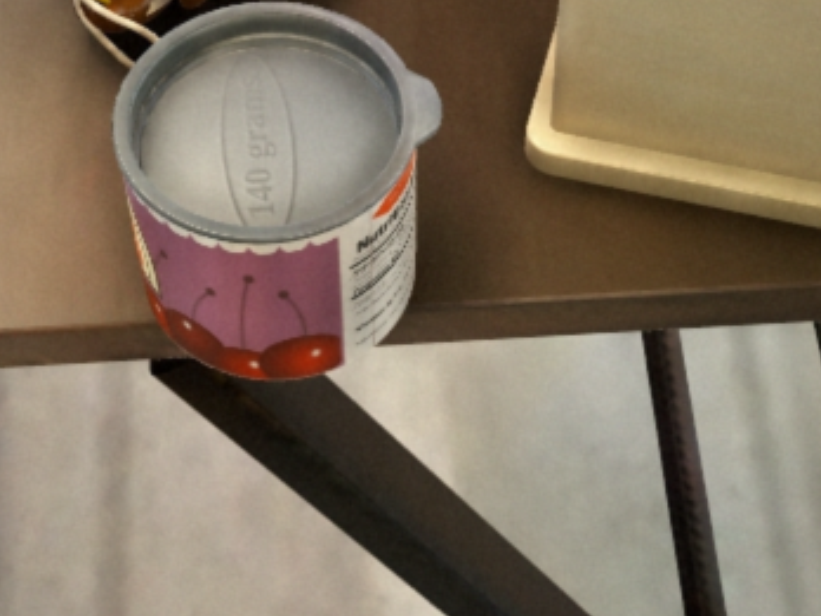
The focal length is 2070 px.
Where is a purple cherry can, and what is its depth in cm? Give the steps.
Pixel: (234, 298)
Opposite edges: (144, 282), (415, 260)
Size in pixels = sqrt((415 - 144)^2 + (282 - 260)^2) = 272 px
Physical size: about 6.1 cm
Distance from the camera = focal length * physical size / size in pixels = 2070 * 6.1 / 272 = 46.4 cm
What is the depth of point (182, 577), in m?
1.22
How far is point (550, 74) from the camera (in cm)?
50.2
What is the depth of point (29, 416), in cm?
129.7
